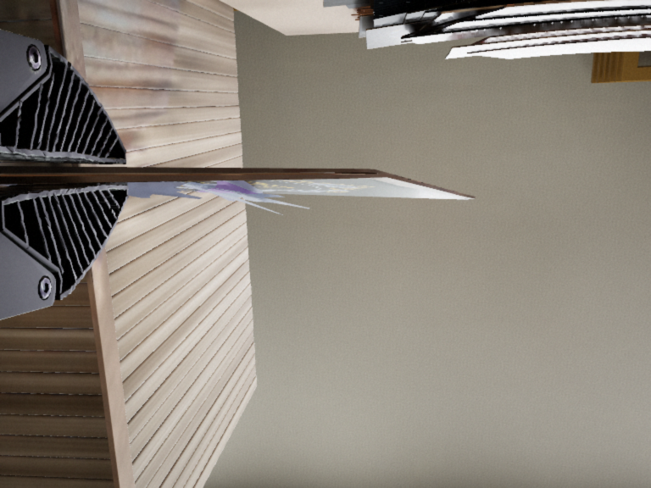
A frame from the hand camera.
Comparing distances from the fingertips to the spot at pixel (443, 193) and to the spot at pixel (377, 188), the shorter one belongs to the spot at pixel (377, 188).
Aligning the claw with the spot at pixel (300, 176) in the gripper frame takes 2.1 inches right and 0.1 inches down.
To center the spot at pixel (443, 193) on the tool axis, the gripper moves 4.7 inches right and 0.5 inches down.
